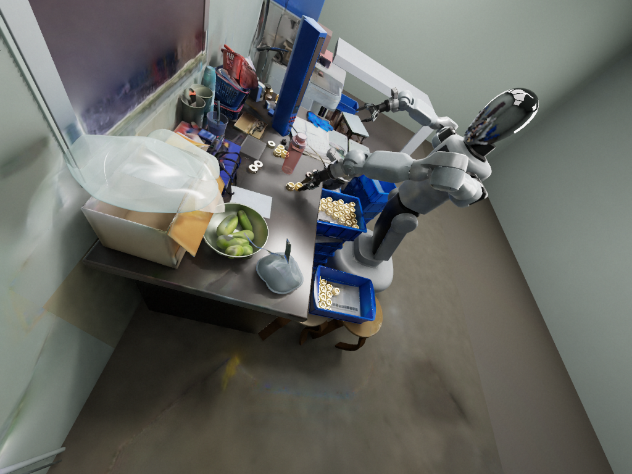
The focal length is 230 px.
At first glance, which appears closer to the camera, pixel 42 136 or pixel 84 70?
pixel 42 136

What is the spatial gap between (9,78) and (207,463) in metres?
1.44

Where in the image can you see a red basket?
[239,72]

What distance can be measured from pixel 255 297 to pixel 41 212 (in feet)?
1.74

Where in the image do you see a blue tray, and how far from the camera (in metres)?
(365, 299), 1.284 metres

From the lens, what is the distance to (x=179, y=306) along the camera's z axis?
1112 millimetres

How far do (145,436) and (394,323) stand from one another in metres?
1.66

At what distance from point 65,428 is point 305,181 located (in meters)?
1.39

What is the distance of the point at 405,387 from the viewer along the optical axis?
163.6 centimetres

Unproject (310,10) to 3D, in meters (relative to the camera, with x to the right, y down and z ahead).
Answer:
(-0.039, -1.708, 1.722)

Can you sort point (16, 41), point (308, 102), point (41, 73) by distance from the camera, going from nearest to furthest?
point (16, 41), point (41, 73), point (308, 102)

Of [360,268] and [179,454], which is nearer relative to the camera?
[179,454]

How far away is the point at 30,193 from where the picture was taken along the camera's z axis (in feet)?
1.41

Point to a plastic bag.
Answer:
(103, 162)

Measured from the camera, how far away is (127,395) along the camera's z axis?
40.95 inches

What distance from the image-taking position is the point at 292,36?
187.0 centimetres

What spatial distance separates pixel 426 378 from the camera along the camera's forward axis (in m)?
1.74

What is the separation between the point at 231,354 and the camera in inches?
50.84

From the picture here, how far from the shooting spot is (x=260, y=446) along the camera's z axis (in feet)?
3.75

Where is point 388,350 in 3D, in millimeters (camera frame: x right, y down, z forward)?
(549, 857, 1731)
